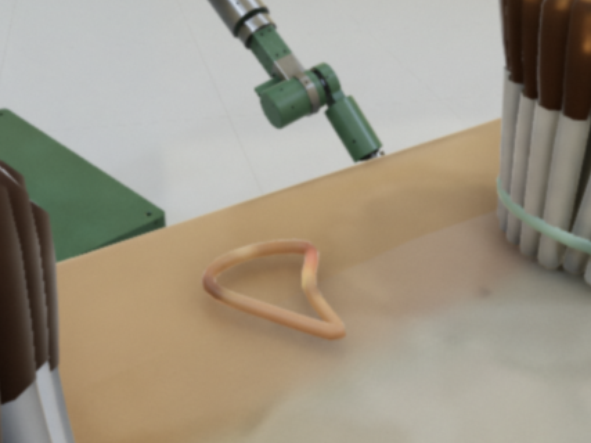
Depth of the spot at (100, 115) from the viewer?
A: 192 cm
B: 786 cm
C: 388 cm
A
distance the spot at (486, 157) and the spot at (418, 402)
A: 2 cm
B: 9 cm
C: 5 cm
B
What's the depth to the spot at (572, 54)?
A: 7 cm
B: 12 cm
B
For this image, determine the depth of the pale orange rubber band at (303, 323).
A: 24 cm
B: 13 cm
B
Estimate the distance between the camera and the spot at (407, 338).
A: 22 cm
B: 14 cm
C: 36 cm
B
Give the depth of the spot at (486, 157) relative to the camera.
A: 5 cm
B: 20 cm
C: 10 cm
B
